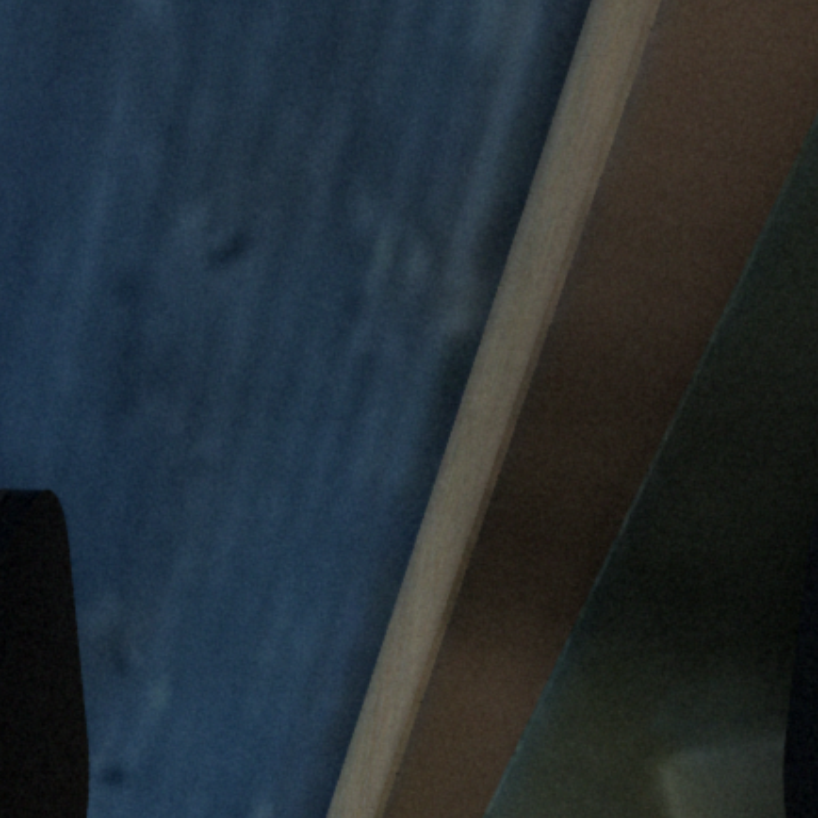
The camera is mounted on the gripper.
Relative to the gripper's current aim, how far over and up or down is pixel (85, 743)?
1.9 cm to the left, then 0.6 cm down
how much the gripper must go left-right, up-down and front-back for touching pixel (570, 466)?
1.0 cm to the right, then 0.0 cm up, then 2.9 cm forward
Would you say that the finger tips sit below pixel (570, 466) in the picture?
yes
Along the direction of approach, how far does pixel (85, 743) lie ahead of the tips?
0.6 cm
